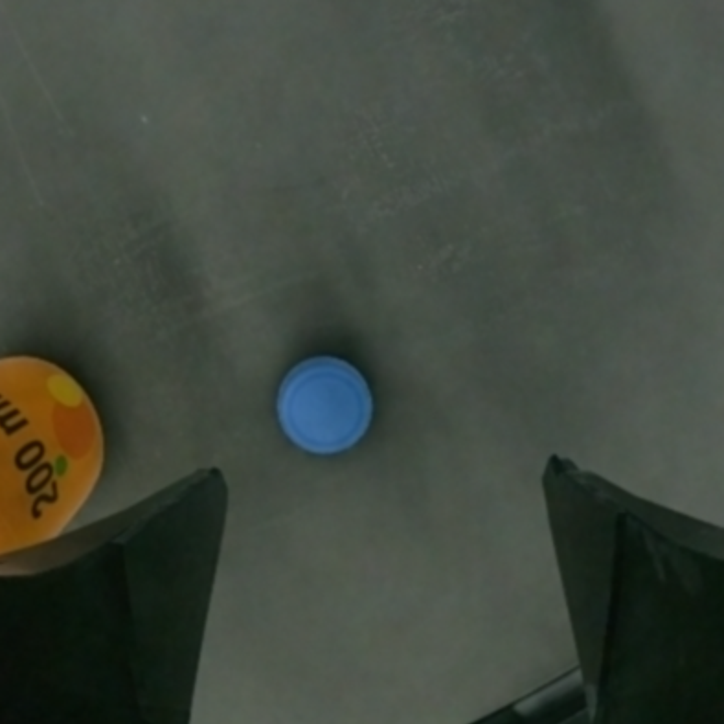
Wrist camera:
The blue bottle cap at [340, 405] width in inches? Leave out the unit.
1.3

